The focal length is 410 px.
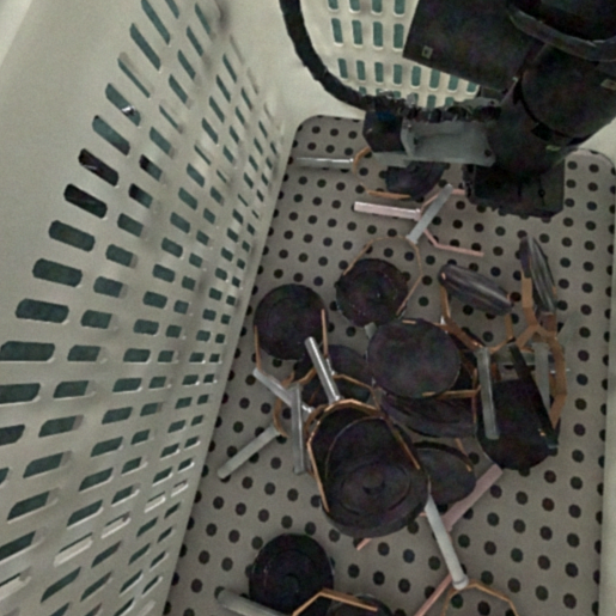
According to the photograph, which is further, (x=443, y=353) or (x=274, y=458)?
(x=274, y=458)

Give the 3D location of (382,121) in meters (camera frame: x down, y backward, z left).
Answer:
(-0.134, -0.272, -0.054)

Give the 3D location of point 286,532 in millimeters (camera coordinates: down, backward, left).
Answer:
(177, -364, 14)

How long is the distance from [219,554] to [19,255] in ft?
0.997

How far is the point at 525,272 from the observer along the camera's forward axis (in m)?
0.302

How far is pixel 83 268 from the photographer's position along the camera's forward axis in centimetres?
19.3

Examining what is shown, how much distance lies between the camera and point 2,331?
166 mm

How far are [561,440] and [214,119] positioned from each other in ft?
1.190

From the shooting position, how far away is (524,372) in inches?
9.59

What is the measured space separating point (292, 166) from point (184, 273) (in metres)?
0.195

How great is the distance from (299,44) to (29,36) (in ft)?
0.374

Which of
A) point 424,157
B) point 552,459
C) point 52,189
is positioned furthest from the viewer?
point 552,459

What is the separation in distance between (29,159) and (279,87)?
25.6 centimetres

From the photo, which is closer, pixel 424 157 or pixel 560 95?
pixel 560 95

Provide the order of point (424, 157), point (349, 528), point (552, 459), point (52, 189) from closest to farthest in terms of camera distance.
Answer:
point (52, 189)
point (349, 528)
point (424, 157)
point (552, 459)

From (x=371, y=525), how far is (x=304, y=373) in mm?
145

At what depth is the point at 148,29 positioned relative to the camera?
18.9cm

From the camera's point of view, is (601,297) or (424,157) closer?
(424,157)

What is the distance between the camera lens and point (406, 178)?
14.48 inches

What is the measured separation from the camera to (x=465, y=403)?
313 mm

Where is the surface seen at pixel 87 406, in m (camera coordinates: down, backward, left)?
(0.045, -0.222, 0.106)

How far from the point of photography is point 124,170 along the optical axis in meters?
0.200

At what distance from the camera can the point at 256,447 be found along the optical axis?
36.7cm
